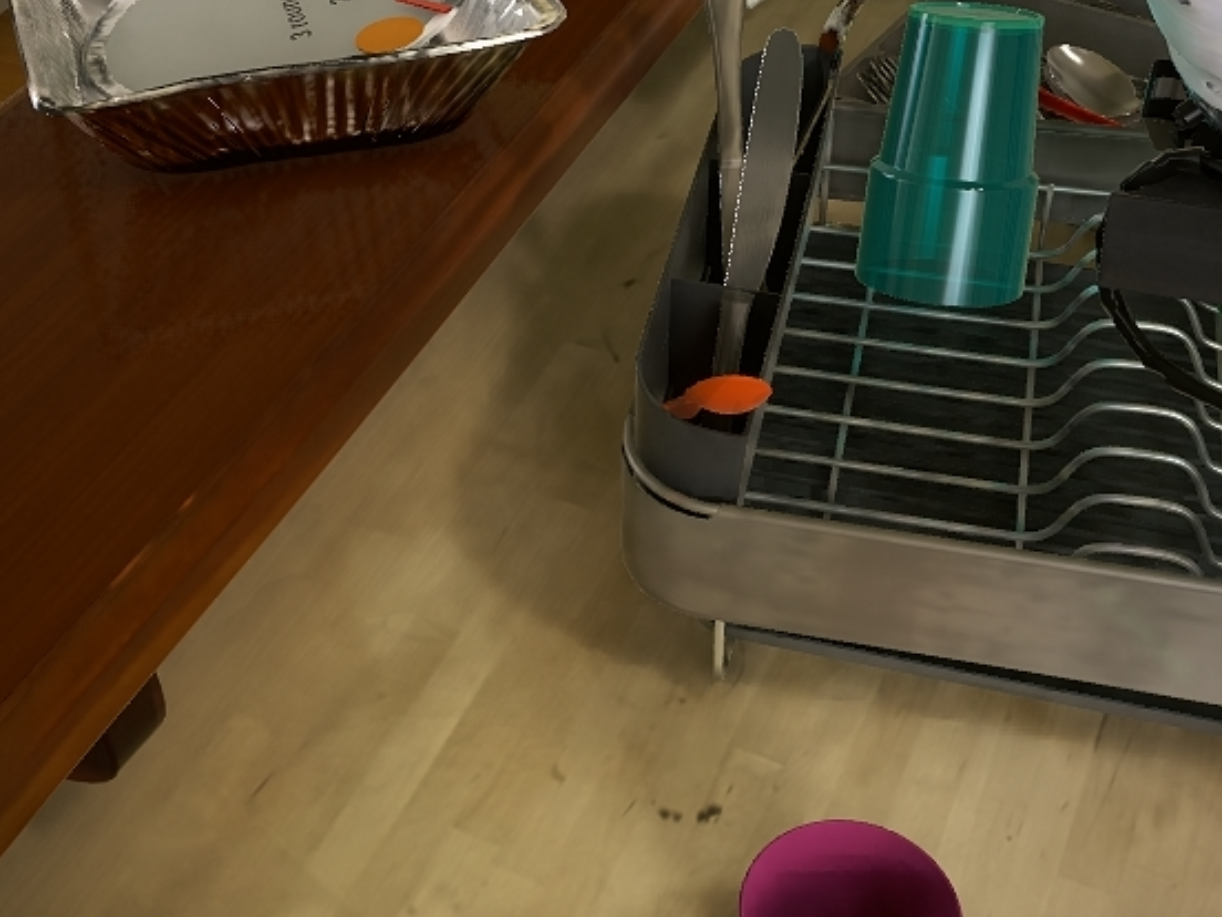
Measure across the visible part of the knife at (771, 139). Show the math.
Physical size ≈ 11.7 cm
Opposite edges: (747, 290), (790, 31)
Apparent size = √((790 - 747)² + (290 - 31)²) = 263 px
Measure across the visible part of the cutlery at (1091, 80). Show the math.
Physical size ≈ 6.3 cm
Opposite edges: (1057, 46), (1125, 114)
Apparent size = √((1125 - 1057)² + (114 - 46)²) = 96 px
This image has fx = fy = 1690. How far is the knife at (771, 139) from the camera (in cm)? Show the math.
Depth = focal length × physical size / apparent size = 1690 × 11.7 / 263 = 75.2 cm
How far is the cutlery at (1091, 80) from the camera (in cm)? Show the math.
Depth = focal length × physical size / apparent size = 1690 × 6.3 / 96 = 110.9 cm
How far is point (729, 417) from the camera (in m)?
0.74
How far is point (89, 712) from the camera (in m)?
0.60
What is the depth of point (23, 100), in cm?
86.7
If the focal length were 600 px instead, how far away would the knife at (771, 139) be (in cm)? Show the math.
Depth = focal length × physical size / apparent size = 600 × 11.7 / 263 = 26.7 cm
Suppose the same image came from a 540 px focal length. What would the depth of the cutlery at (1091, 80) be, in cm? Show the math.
Depth = focal length × physical size / apparent size = 540 × 6.3 / 96 = 35.4 cm
